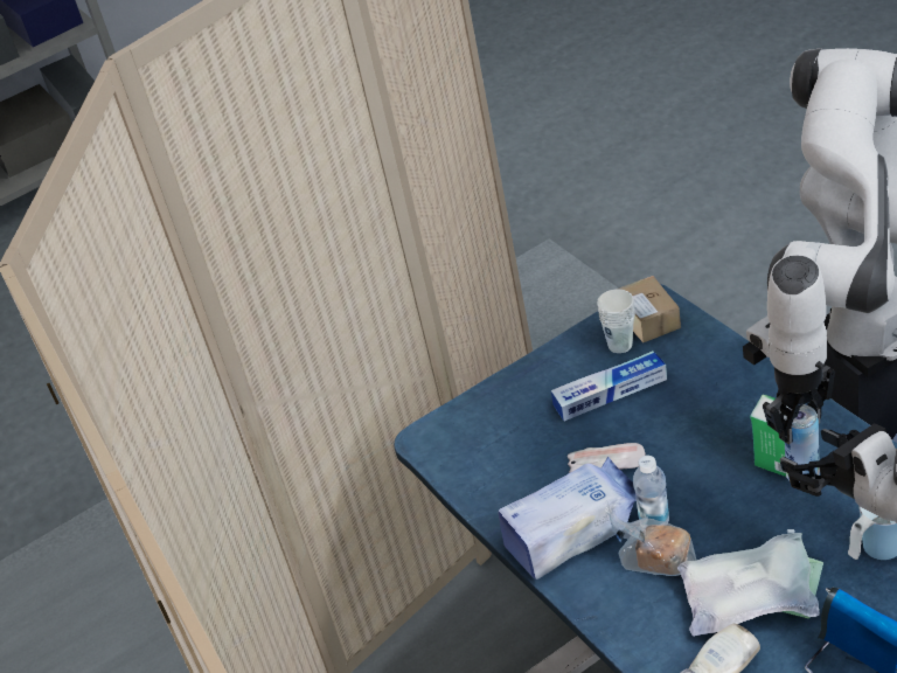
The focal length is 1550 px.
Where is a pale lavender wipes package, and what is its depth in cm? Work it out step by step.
Pixel: (549, 522)
Opposite edges: (508, 550), (630, 480)
Apparent size = √((630 - 508)² + (550 - 480)²) = 141 px
Physical size ≈ 25.7 cm
Depth = focal length · physical size / apparent size = 1550 · 25.7 / 141 = 282.5 cm
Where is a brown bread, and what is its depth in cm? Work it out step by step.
Pixel: (661, 552)
Opposite edges: (635, 571), (654, 520)
Apparent size = √((654 - 635)² + (571 - 520)²) = 54 px
Physical size ≈ 9.6 cm
Depth = focal length · physical size / apparent size = 1550 · 9.6 / 54 = 275.6 cm
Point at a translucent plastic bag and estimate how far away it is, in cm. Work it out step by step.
Pixel: (755, 591)
Opposite edges: (687, 595), (810, 571)
Apparent size = √((810 - 687)² + (595 - 571)²) = 125 px
Physical size ≈ 21.3 cm
Depth = focal length · physical size / apparent size = 1550 · 21.3 / 125 = 264.1 cm
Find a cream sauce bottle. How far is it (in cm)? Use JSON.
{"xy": [716, 653], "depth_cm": 254.7}
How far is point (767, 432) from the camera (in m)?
2.817
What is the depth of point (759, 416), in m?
2.816
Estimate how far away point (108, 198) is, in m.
2.444
